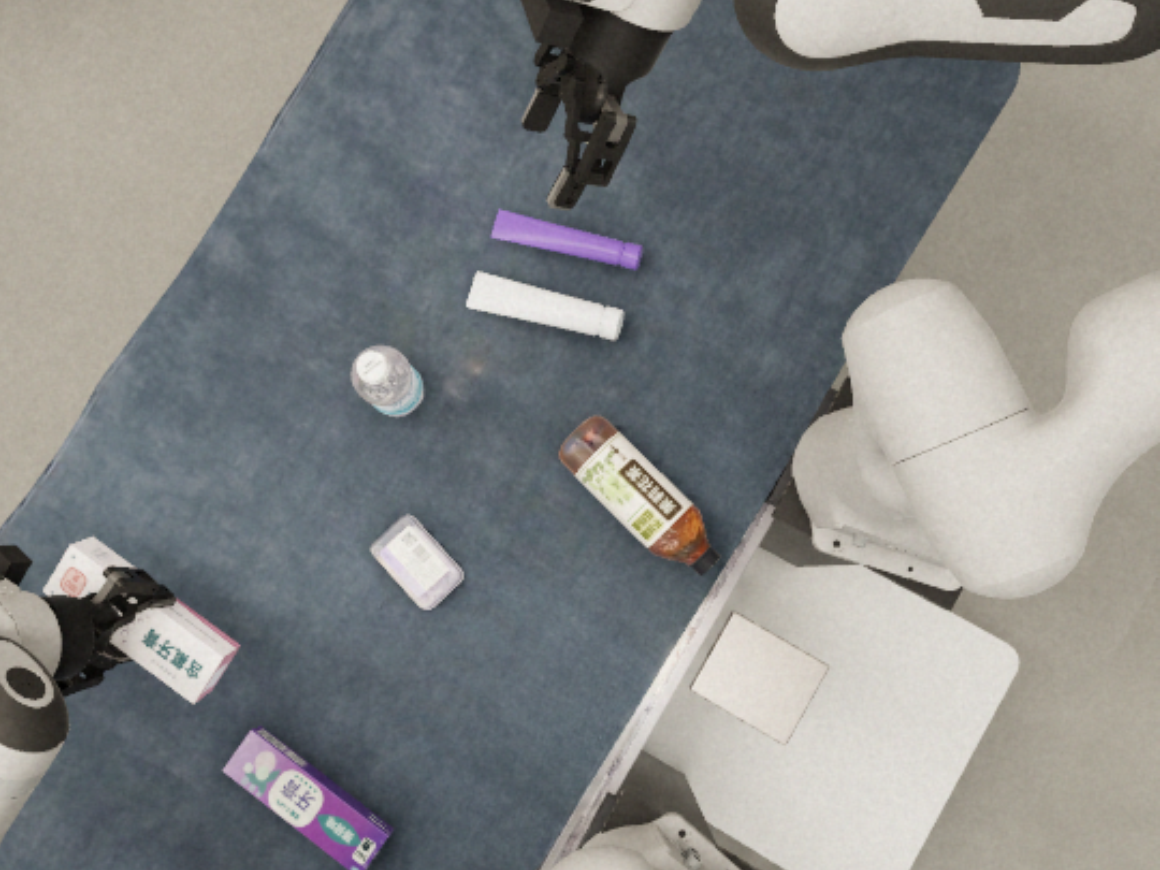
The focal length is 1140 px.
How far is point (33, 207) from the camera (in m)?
2.17
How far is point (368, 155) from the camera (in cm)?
132.7
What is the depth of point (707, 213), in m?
1.28
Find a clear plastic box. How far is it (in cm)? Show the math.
Location: (435, 576)
Edge pixels: (386, 529), (445, 594)
Size in the image = sqrt((445 - 386)^2 + (594 - 529)^2) = 88 px
True size: about 9.5 cm
Depth = focal length * true size / size in the image = 1140 * 9.5 / 88 = 123.1 cm
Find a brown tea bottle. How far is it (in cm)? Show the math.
Location: (606, 456)
Edge pixels: (573, 429), (699, 556)
Size in the image = sqrt((699 - 573)^2 + (556 - 429)^2) = 179 px
True size: about 18.4 cm
Depth = focal length * true size / size in the image = 1140 * 18.4 / 179 = 117.2 cm
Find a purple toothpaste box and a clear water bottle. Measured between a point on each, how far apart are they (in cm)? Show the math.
Purple toothpaste box: at (295, 780), depth: about 120.6 cm
Clear water bottle: at (396, 398), depth: about 116.8 cm
Gap across the image: about 41.8 cm
Depth gap = 120.6 - 116.8 = 3.8 cm
Total distance = sqrt(gap across the image^2 + depth gap^2) = sqrt(41.8^2 + 3.8^2) = 42.0 cm
